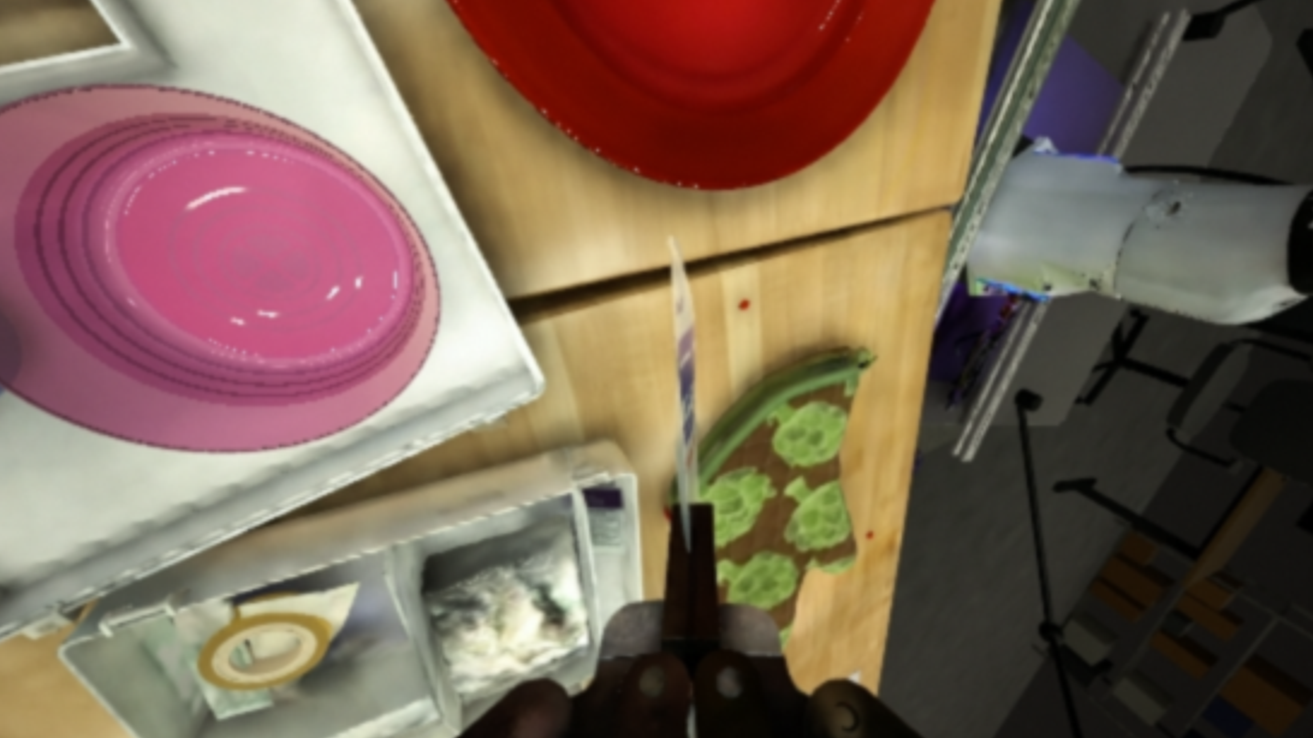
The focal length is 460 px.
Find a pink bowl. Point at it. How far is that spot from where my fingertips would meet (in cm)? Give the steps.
Where the fingertips would meet: pixel (694, 530), depth ~ 12.3 cm
Pink bowl: pixel (94, 207), depth ~ 15.6 cm
Forward = object depth - fingertip depth = 15.6 - 12.3 = 3.3 cm
Right of the fingertips ~ -20.4 cm
Down from the fingertips ~ -9.6 cm
Distance = sqrt(forward**2 + right**2 + down**2) = sqrt(3.3**2 + (-20.4)**2 + (-9.6)**2) = 22.8 cm
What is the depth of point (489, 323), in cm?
23.1
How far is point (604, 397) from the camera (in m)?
0.281
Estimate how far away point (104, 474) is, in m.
0.188
